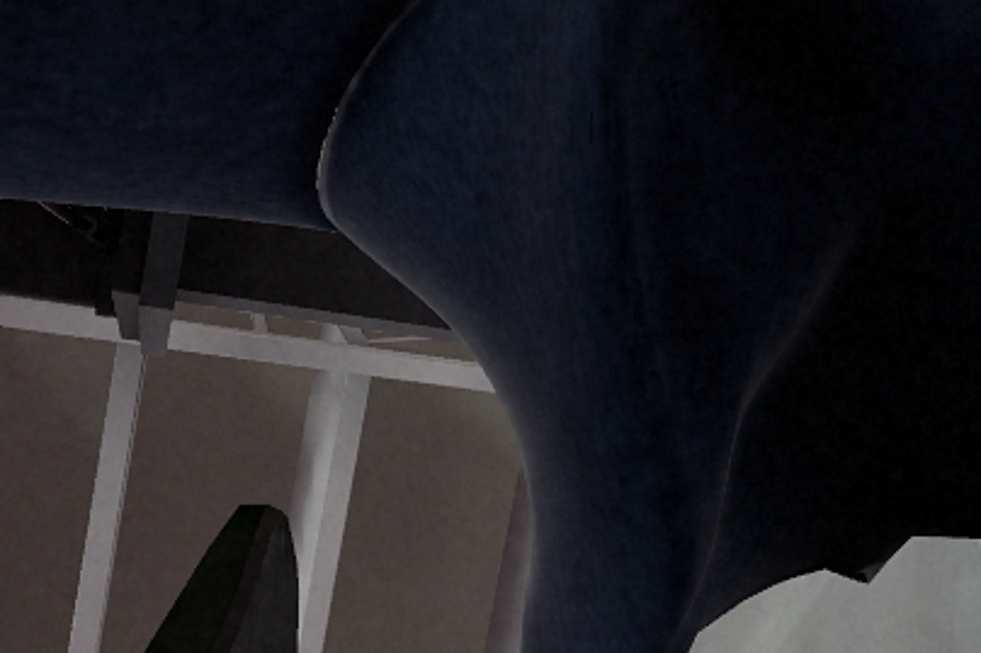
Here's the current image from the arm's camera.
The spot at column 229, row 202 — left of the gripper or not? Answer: Yes
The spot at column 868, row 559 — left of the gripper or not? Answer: No
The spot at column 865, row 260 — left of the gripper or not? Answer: No
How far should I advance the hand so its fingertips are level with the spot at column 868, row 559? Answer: 53 mm
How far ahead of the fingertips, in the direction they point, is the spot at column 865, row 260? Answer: 65 mm
